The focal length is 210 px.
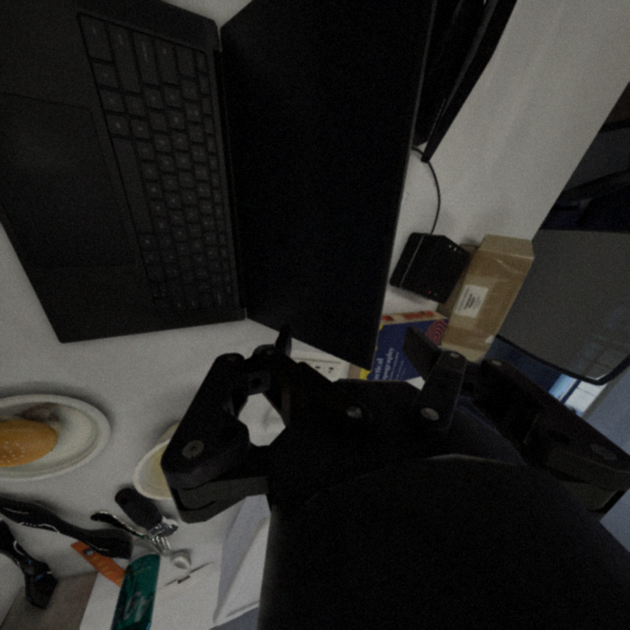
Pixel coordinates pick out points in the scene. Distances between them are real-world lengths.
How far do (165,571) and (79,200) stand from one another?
823mm

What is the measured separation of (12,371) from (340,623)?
1.507 feet

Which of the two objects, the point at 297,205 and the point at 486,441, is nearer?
the point at 486,441

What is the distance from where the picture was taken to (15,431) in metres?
0.266

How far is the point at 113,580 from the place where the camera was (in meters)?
0.464

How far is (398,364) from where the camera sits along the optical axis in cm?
52.4

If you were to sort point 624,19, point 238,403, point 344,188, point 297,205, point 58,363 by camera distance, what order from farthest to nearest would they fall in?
point 624,19
point 58,363
point 297,205
point 344,188
point 238,403

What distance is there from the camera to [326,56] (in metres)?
0.175

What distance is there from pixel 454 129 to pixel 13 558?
104.0cm

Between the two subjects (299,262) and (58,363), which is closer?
(299,262)

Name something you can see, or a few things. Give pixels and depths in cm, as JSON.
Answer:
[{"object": "green soda can", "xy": [146, 564], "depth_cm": 45.7}, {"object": "black box", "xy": [434, 267], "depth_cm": 41.0}, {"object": "toy bun", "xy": [15, 439], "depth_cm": 26.7}]

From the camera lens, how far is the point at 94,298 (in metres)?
0.265

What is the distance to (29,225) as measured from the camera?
22.2cm

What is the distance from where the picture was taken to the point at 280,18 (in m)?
0.188

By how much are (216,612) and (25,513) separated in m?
0.443

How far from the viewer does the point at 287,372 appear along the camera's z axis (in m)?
0.091

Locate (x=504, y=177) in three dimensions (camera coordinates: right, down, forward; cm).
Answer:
(44.1, -32.0, 49.5)

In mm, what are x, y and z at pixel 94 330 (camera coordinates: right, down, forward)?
(-288, 21, 277)
